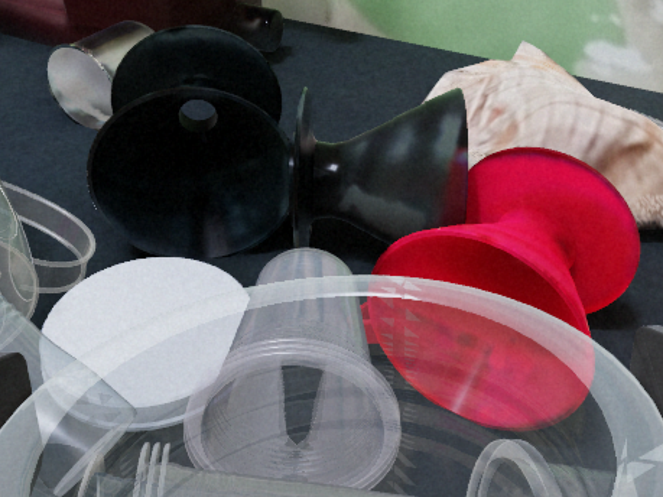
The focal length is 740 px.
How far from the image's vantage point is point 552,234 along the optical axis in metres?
0.290

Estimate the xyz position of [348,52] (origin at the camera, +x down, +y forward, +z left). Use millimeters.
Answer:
(-146, 545, -13)

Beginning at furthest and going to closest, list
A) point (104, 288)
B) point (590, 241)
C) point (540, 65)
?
point (540, 65) > point (104, 288) > point (590, 241)

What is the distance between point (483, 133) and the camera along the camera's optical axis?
401mm

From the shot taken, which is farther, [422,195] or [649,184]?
[649,184]

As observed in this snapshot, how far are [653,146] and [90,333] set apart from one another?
274 mm

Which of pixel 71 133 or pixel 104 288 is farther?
pixel 71 133

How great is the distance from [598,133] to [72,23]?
1.182 ft

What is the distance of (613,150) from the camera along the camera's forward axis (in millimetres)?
352

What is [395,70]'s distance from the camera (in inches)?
20.70

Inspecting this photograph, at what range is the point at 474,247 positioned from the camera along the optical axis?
0.304m

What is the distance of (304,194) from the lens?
32.1 cm

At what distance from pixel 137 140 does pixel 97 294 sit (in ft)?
0.256

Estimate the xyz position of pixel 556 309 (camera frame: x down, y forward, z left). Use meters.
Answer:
(0.024, 0.291, -0.090)

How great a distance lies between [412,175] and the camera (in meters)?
0.308

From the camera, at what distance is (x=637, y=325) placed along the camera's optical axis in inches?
13.08
